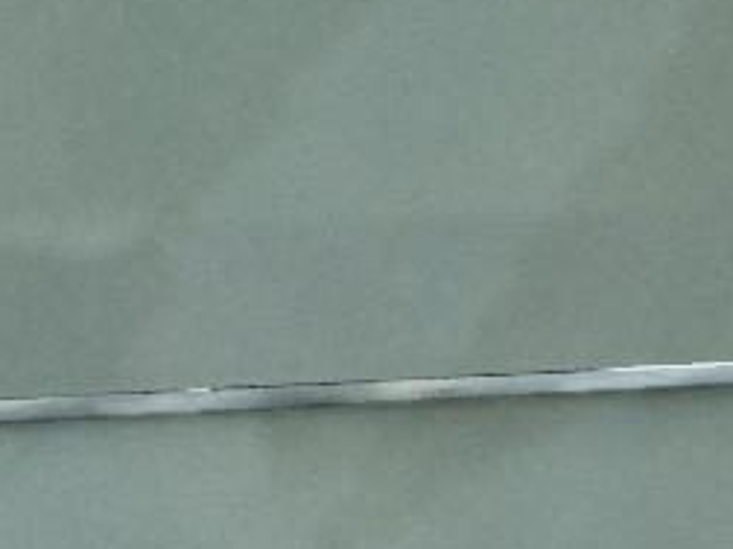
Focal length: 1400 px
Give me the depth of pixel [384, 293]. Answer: Looks like 14.5 cm.
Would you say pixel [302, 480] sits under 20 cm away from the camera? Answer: yep
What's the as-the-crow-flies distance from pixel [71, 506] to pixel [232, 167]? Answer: That's roughly 3.8 cm.
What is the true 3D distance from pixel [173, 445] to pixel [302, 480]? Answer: Around 1.5 cm.
